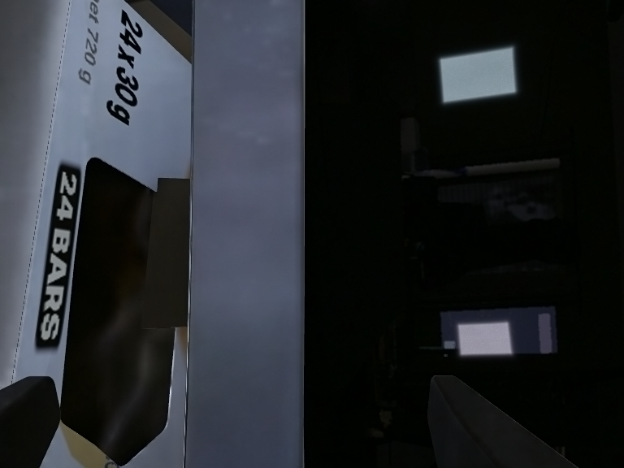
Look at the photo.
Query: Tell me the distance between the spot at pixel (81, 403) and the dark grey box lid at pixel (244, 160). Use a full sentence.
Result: Between the spot at pixel (81, 403) and the dark grey box lid at pixel (244, 160), the distance is 13.2 cm.
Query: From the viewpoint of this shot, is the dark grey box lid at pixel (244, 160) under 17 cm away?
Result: Yes.
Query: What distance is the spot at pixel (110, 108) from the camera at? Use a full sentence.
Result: The estimated depth of the spot at pixel (110, 108) from the camera is 19.4 cm.
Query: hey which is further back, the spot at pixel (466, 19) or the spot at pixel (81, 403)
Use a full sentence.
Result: Comparing the spot at pixel (81, 403) and the spot at pixel (466, 19), the more distant object is the spot at pixel (466, 19).
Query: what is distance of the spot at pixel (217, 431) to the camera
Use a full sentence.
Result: From where the picture was taken, the spot at pixel (217, 431) is about 11.8 cm away.
